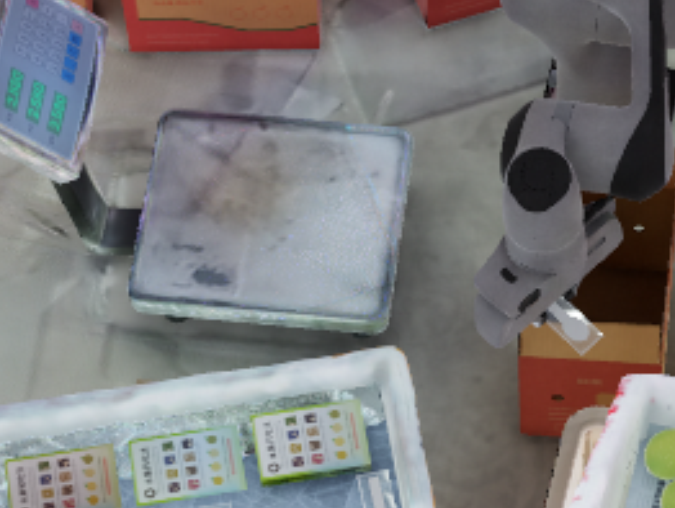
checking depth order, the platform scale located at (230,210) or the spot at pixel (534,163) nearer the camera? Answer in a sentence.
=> Comparing the platform scale located at (230,210) with the spot at pixel (534,163), the nearer to the camera is the spot at pixel (534,163).
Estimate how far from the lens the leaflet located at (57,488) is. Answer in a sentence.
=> In camera coordinates, the leaflet located at (57,488) has a depth of 4.03 metres.
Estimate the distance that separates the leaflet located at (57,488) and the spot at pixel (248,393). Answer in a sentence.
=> From the leaflet located at (57,488) to the spot at pixel (248,393) it is 0.25 metres.
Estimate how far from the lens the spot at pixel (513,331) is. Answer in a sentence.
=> The z-distance from the camera to the spot at pixel (513,331) is 3.92 metres.
